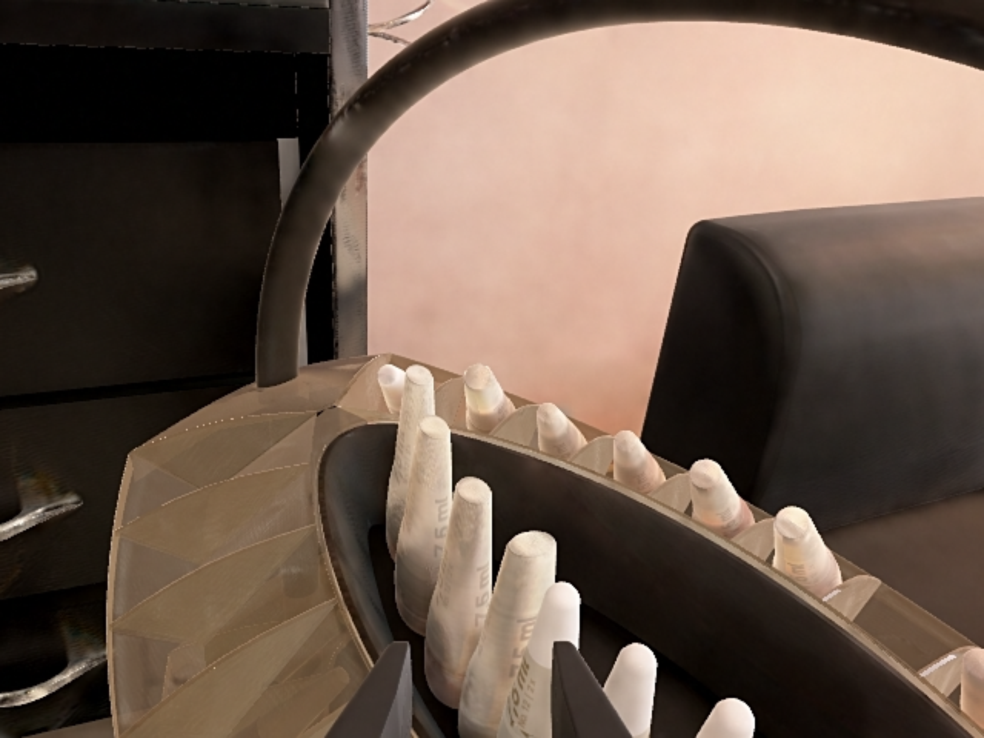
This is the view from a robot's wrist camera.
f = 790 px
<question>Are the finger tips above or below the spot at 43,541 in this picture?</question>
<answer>below</answer>
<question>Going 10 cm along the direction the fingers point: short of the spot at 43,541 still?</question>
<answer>yes</answer>
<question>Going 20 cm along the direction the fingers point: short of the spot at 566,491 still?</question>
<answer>no</answer>
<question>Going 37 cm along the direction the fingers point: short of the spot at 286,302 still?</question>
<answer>no</answer>
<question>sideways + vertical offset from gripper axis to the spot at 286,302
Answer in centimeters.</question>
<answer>8.4 left / 1.7 down</answer>
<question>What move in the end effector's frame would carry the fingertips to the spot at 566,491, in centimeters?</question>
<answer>3.1 right / 7.8 down / 16.5 forward</answer>
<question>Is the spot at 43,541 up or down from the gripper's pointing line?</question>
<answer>down</answer>
